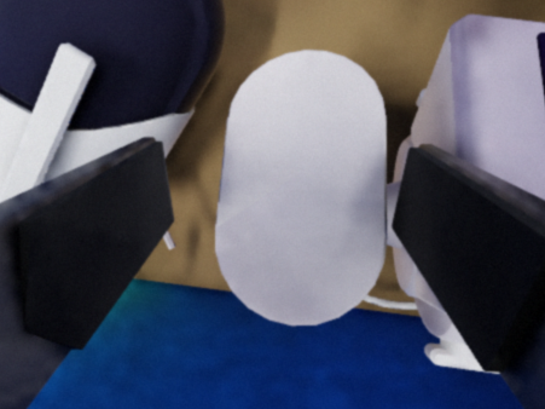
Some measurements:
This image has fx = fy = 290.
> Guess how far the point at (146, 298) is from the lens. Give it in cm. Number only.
29.4
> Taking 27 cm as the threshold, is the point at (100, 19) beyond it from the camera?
No.
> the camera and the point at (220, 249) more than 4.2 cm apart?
Yes.
